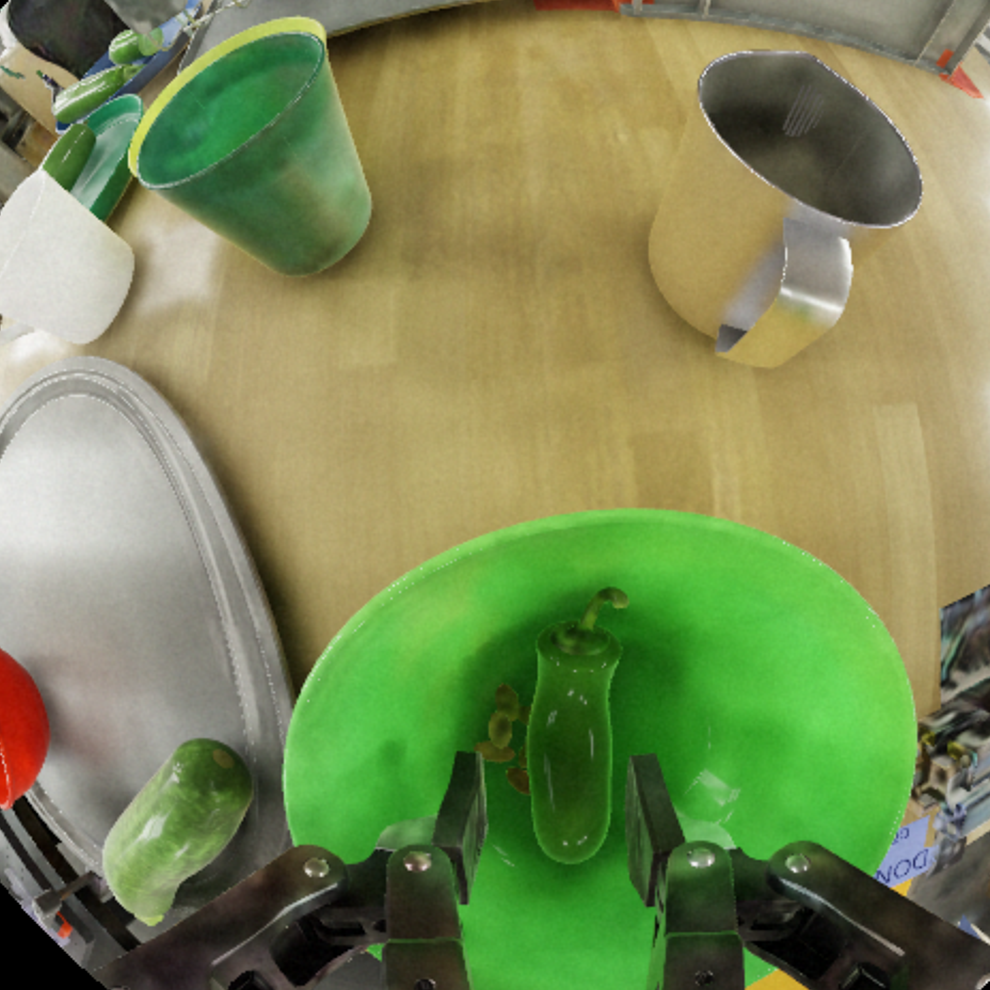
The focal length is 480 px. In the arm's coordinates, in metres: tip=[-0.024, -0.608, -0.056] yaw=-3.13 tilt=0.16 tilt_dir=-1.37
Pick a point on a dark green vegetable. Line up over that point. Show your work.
Dark green vegetable: pixel (568, 809)
Going straight down, the gripper lands at: (555, 766)
Offset right in the image ≈ 0.004 m
Offset up in the image ≈ -0.016 m
Image right, in the arm's axes = (cos(yaw), sin(yaw)) = (cos(-3.13), sin(-3.13)) = (-1.000, -0.012)
Image up, in the arm's axes = (-sin(yaw), cos(yaw)) = (0.012, -1.000)
Move = offset right · image right + offset up · image up = 0.004 · (-1.000, -0.012) + (-0.016) · (0.012, -1.000) = (-0.004, 0.016) m
Goal = tip + move = (-0.024, -0.608) + (-0.004, 0.016) = (-0.028, -0.592) m
Length of the move = √((-0.004)² + 0.016²) = 0.016 m
Lined up already (within 0.02 m)? 0.016 < 0.02, so yes
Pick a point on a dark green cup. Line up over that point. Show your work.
Dark green cup: pixel (295, 176)
Going straight down, the gripper lands at: (555, 766)
Offset right in the image ≈ -0.081 m
Offset up in the image ≈ 0.175 m
Image right, in the arm's axes = (cos(yaw), sin(yaw)) = (cos(-3.13), sin(-3.13)) = (-1.000, -0.012)
Image up, in the arm's axes = (-sin(yaw), cos(yaw)) = (0.012, -1.000)
Move = offset right · image right + offset up · image up = -0.081 · (-1.000, -0.012) + 0.175 · (0.012, -1.000) = (0.083, -0.174) m
Goal = tip + move = (-0.024, -0.608) + (0.083, -0.174) = (0.059, -0.782) m
Length of the move = √(0.083² + (-0.174)²) = 0.193 m
Lined up already (within 0.02 m)? 0.193 ≥ 0.02, so no
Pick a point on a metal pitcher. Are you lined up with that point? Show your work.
Metal pitcher: pixel (777, 129)
Going straight down, the gripper lands at: (555, 766)
Offset right in the image ≈ 0.079 m
Offset up in the image ≈ 0.200 m
Image right, in the arm's axes = (cos(yaw), sin(yaw)) = (cos(-3.13), sin(-3.13)) = (-1.000, -0.012)
Image up, in the arm's axes = (-sin(yaw), cos(yaw)) = (0.012, -1.000)
Move = offset right · image right + offset up · image up = 0.079 · (-1.000, -0.012) + 0.200 · (0.012, -1.000) = (-0.077, -0.201) m
Goal = tip + move = (-0.024, -0.608) + (-0.077, -0.201) = (-0.101, -0.809) m
Length of the move = √((-0.077)² + (-0.201)²) = 0.215 m
Lined up (within 0.02 m)? 0.215 ≥ 0.02, so no
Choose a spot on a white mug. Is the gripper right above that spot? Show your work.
White mug: pixel (41, 252)
Going straight down, the gripper lands at: (555, 766)
Offset right in the image ≈ -0.229 m
Offset up in the image ≈ 0.178 m
Image right, in the arm's axes = (cos(yaw), sin(yaw)) = (cos(-3.13), sin(-3.13)) = (-1.000, -0.012)
Image up, in the arm's axes = (-sin(yaw), cos(yaw)) = (0.012, -1.000)
Move = offset right · image right + offset up · image up = -0.229 · (-1.000, -0.012) + 0.178 · (0.012, -1.000) = (0.231, -0.175) m
Goal = tip + move = (-0.024, -0.608) + (0.231, -0.175) = (0.207, -0.783) m
Length of the move = √(0.231² + (-0.175)²) = 0.290 m
Lined up (within 0.02 m)? 0.290 ≥ 0.02, so no
